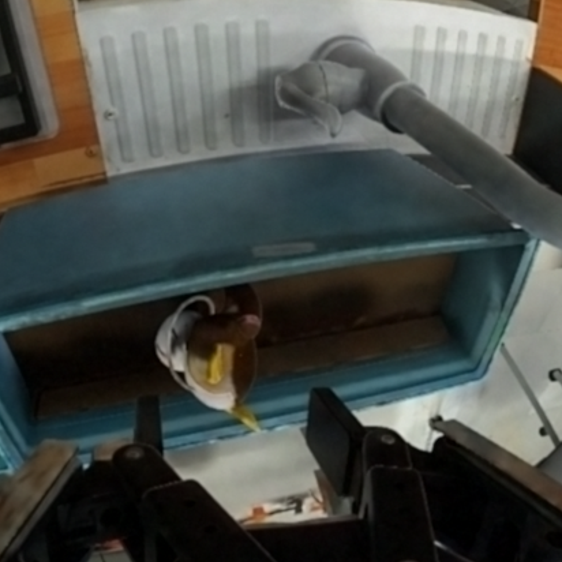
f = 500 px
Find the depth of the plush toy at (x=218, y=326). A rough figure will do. 19 cm.
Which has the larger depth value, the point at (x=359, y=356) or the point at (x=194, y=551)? The point at (x=359, y=356).
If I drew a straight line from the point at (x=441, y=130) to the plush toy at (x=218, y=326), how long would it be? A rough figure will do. 14 cm.
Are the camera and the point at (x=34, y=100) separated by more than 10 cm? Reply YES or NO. YES.
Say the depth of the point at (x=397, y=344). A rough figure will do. 27 cm.
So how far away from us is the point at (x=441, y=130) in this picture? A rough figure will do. 22 cm.
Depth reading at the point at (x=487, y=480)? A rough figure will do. 11 cm.
